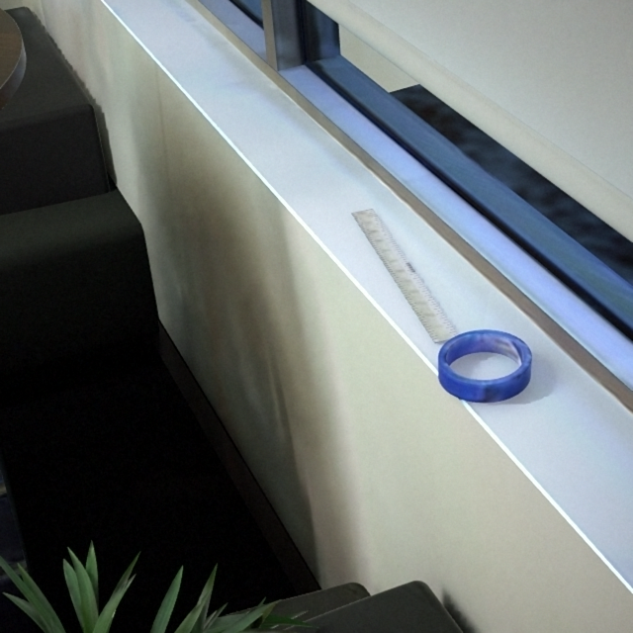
(1) What is the distance between the blue tape roll at (514, 348) and the spot at (273, 594), measured point to point, in feet? A rough figure will do. Digits only.
Solution: 4
(2) What is the distance between the ruler at (376, 233) and the potted plant at (86, 598), measured point to point, in feet? A rough figure will do. Digits only.
Solution: 2
(3) What is the distance between the spot at (62, 235) and the spot at (159, 598), measured point to point, in feet? A rough figure will do. Digits only.
Solution: 3
(4) What is the distance between the spot at (226, 583) and the spot at (309, 238), measured point to point, in feet? A rough figure will do. Digits only.
Solution: 3
